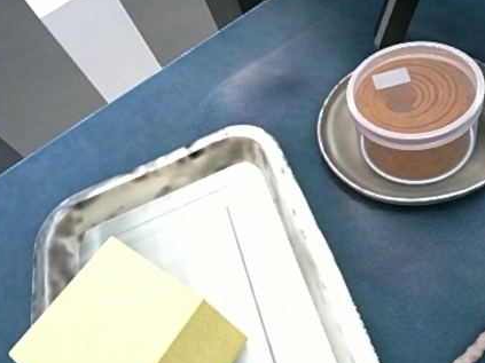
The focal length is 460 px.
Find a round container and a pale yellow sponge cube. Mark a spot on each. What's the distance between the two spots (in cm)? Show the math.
Round container: at (428, 87), depth ≈ 27.5 cm
Pale yellow sponge cube: at (140, 332), depth ≈ 20.7 cm
Difference in the image plane ≈ 19.3 cm
Depth difference = 27.5 - 20.7 = 6.8 cm
Total distance = √(difference in the image plane² + depth difference²) = √(19.3² + 6.8²) = 20.5 cm
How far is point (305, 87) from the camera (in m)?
0.378
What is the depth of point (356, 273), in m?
0.274
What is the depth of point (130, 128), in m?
0.398
